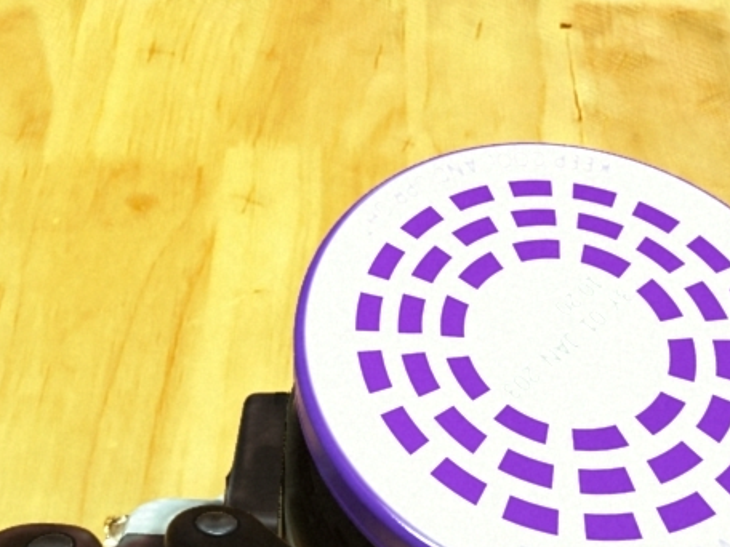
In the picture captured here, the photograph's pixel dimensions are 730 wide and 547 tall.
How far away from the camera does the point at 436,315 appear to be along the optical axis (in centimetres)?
12.4

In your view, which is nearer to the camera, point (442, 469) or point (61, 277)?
point (442, 469)

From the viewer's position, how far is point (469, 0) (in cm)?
49.4

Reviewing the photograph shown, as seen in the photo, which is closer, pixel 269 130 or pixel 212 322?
pixel 212 322

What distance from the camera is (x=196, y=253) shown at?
0.390m

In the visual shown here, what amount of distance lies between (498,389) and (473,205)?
27mm

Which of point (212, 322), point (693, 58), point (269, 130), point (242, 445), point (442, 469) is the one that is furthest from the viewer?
point (693, 58)

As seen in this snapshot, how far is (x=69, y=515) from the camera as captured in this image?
325 millimetres

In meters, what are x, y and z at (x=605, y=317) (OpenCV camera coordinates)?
(0.029, 0.005, 0.125)

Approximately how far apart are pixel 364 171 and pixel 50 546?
0.323 m

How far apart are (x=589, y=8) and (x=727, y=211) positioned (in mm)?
386

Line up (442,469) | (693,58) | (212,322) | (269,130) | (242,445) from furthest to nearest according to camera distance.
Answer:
(693,58)
(269,130)
(212,322)
(242,445)
(442,469)

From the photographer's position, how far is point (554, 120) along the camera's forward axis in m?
0.449

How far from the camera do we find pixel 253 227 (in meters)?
0.400

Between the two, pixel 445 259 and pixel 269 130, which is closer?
pixel 445 259

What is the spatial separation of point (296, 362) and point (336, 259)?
15 millimetres

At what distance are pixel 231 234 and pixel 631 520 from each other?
301mm

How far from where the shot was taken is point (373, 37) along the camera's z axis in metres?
0.472

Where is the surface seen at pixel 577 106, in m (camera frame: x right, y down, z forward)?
(0.093, -0.074, 0.456)

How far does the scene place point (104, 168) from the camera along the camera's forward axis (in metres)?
0.412

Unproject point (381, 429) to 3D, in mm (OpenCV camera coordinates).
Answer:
(2, 17, 114)

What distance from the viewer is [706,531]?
10.9cm

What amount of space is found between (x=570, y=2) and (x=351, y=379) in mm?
420
